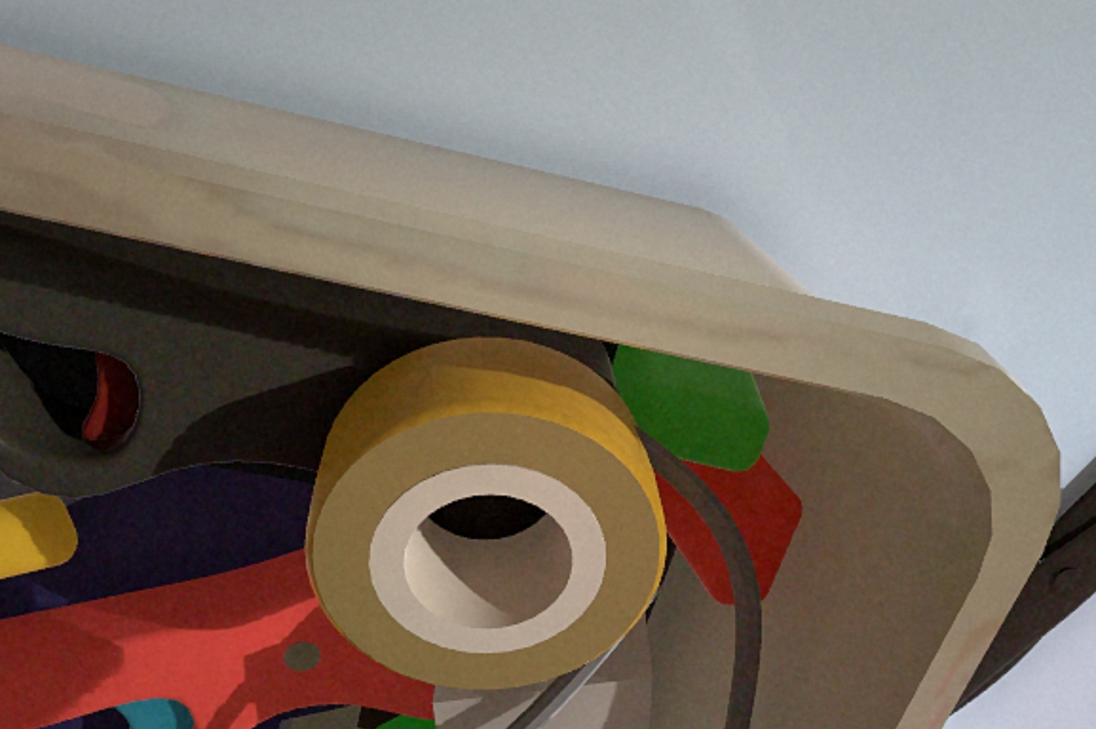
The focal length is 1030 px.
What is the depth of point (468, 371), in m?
0.12
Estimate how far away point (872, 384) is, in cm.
9.9
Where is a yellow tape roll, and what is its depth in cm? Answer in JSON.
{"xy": [610, 532], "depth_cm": 12.2}
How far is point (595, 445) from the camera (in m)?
0.12
